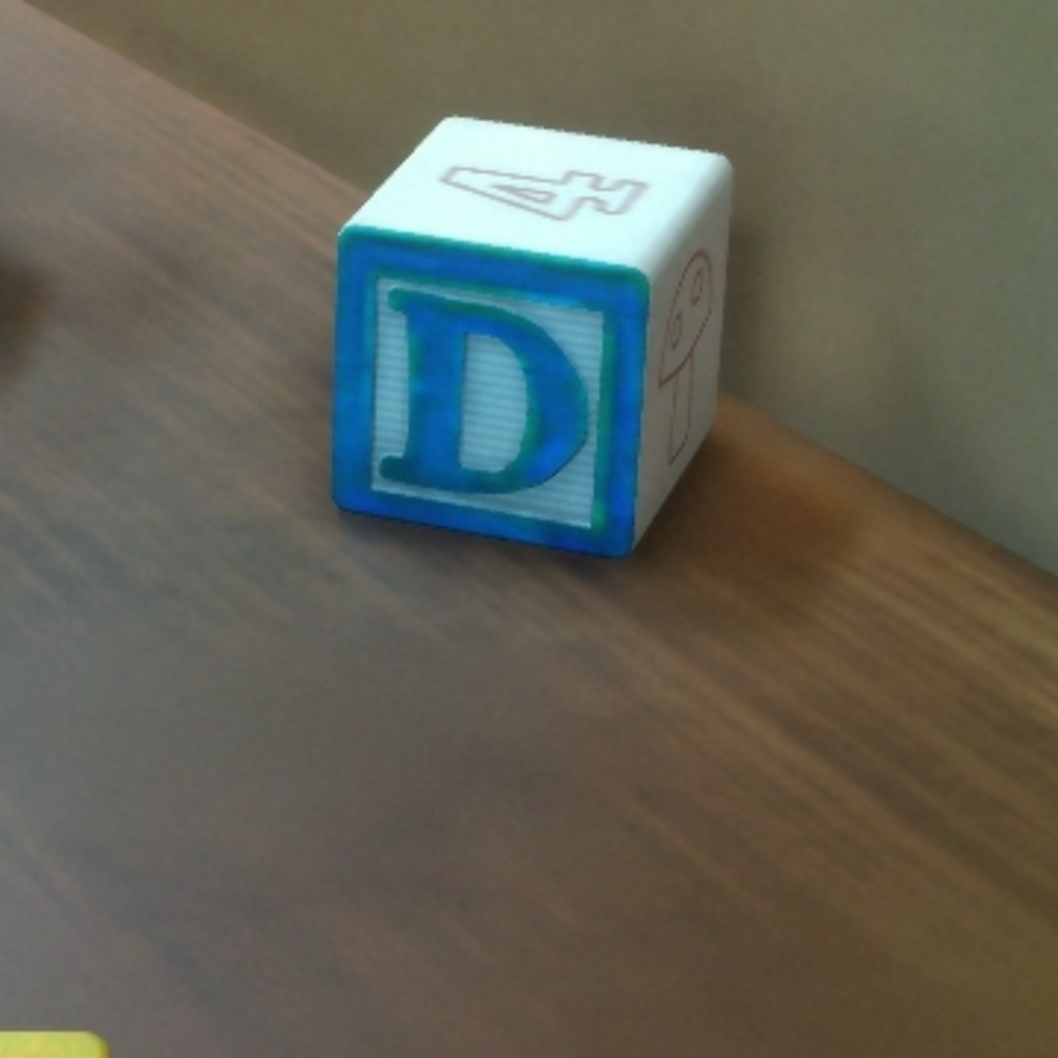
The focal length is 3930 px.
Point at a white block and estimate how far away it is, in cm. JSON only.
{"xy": [530, 377], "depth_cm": 35.9}
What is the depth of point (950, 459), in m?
0.377
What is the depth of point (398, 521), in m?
0.372
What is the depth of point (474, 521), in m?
0.368
